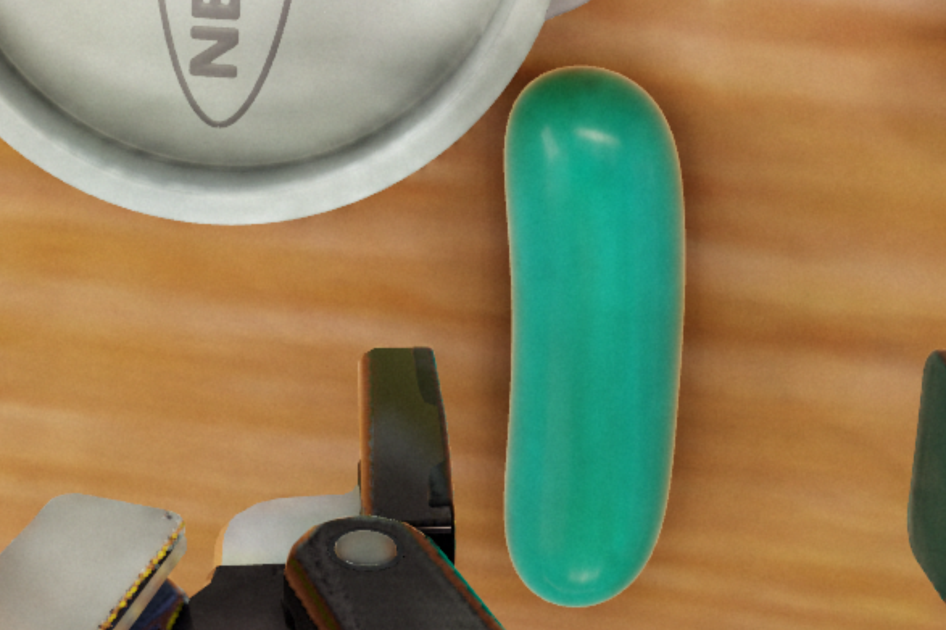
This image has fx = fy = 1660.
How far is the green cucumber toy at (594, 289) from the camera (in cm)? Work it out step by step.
Actual size ≈ 7.0 cm
Endpoints: (594, 66), (594, 605)
Size in the image = 605 − 66 = 539 px
Distance = focal length × actual size / size in the image = 1660 × 7.0 / 539 = 21.6 cm
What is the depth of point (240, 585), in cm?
12.5
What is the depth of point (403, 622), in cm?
11.0
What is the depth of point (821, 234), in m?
0.221
